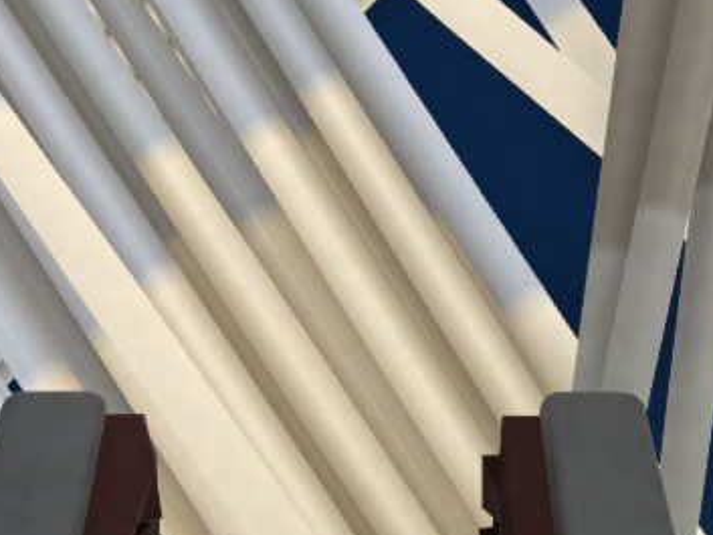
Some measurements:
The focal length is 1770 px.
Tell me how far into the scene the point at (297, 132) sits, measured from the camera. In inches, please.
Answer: 6.4 inches from the camera.
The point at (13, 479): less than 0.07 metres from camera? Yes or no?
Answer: No.
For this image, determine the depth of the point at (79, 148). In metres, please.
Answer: Looks like 0.157 metres.
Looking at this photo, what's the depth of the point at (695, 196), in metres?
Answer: 0.152 metres or so.
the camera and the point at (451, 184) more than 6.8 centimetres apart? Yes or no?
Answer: Yes.
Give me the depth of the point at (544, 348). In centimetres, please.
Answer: Roughly 15.3 centimetres.
